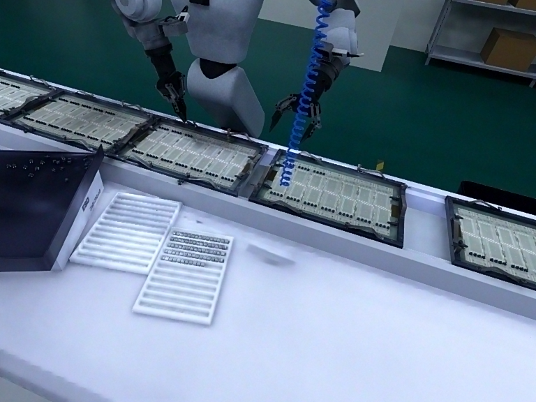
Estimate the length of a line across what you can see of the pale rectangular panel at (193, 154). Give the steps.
Physical size ≈ 30.5 cm
Edge pixels: (142, 140), (242, 169)
Size in the image = √((242 − 142)² + (169 − 140)²) = 104 px
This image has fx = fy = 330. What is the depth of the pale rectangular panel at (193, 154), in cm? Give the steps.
Distance = focal length × physical size ÷ size in the image = 330 × 30.5 ÷ 104 = 96.8 cm
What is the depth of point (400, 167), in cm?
231.2
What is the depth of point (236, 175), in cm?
85.8
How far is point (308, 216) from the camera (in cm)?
76.5
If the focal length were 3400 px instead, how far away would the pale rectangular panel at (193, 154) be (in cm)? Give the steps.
Distance = focal length × physical size ÷ size in the image = 3400 × 30.5 ÷ 104 = 997.1 cm
